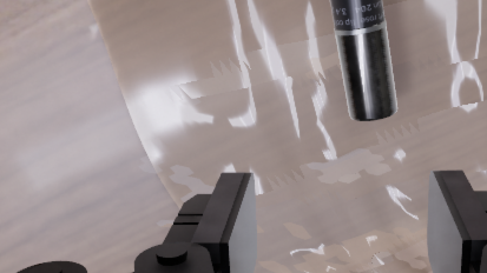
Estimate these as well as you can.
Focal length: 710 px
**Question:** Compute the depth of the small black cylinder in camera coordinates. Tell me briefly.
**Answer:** Around 24.4 cm.

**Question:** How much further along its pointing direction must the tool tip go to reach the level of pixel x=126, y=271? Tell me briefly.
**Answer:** Still 12.2 cm.

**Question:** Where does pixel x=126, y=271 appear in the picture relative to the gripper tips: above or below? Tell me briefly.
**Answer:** Pixel x=126, y=271 appears below the gripper tips in the picture.

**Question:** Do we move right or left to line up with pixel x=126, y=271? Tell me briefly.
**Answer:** Left, as far as I can tell.

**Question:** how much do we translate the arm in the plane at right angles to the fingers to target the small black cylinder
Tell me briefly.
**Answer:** 0.8 cm to the right and 2.9 cm up.

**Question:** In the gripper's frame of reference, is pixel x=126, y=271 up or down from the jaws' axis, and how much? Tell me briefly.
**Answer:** Jog 8.0 cm down.

